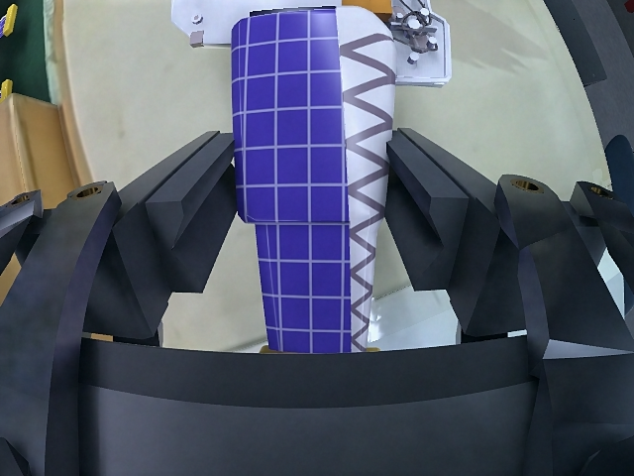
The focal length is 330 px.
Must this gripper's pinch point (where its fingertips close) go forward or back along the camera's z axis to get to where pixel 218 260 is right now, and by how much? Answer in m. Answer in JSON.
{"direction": "forward", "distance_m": 0.106}

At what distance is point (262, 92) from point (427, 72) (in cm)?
5.4

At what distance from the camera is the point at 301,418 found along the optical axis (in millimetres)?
20

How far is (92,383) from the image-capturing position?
0.069ft

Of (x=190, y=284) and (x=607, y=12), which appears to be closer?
(x=190, y=284)

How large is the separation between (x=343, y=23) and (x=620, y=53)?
6.010ft

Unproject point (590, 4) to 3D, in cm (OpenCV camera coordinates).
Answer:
(128.1, -109.1, 86.5)

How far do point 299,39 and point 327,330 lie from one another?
8.8 centimetres

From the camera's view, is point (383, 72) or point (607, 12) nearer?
point (383, 72)

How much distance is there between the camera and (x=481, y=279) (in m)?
0.050

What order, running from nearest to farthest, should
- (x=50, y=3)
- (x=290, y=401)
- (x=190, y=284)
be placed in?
(x=290, y=401)
(x=190, y=284)
(x=50, y=3)

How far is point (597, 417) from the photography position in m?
0.013

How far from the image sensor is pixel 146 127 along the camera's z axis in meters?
0.202

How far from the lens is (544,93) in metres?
0.204

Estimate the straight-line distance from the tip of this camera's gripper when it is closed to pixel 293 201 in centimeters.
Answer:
2.4

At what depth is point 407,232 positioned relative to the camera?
0.247ft

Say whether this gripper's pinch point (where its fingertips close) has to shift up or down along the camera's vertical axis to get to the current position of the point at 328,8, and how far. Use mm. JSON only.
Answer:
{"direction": "up", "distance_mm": 45}

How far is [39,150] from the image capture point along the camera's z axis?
17.0 cm

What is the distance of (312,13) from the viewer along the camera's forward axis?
0.272 ft

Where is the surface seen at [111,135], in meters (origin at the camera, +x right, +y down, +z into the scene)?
(-0.152, -0.076, 0.202)

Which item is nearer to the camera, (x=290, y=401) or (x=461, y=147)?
(x=290, y=401)

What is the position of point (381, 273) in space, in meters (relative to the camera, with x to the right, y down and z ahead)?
(0.044, 0.024, 0.217)

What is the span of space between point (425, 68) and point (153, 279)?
100mm

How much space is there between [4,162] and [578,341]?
10.87 inches

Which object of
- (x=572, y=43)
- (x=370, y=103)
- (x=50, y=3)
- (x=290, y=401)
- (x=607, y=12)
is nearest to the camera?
(x=290, y=401)

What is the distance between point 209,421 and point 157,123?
0.757 feet

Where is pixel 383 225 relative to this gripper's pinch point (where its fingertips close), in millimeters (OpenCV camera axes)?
(47, 19, 105)
